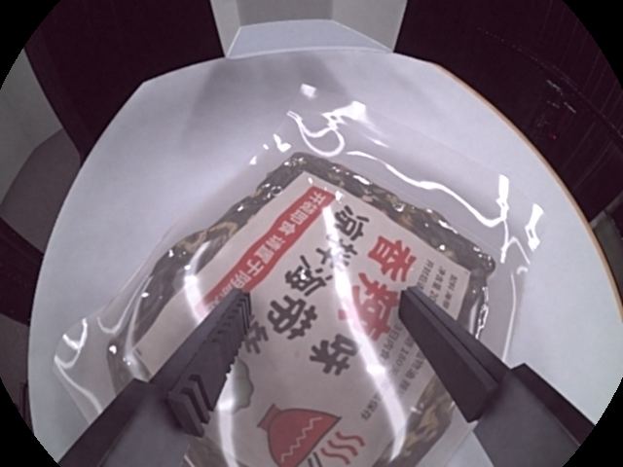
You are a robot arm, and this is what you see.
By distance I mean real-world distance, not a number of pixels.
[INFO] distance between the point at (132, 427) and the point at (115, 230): 14.9 cm
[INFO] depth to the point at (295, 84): 21.6 cm
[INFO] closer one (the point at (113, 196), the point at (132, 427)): The point at (132, 427)
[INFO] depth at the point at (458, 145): 16.5 cm
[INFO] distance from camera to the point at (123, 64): 82.1 cm
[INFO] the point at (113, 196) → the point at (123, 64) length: 153.1 cm
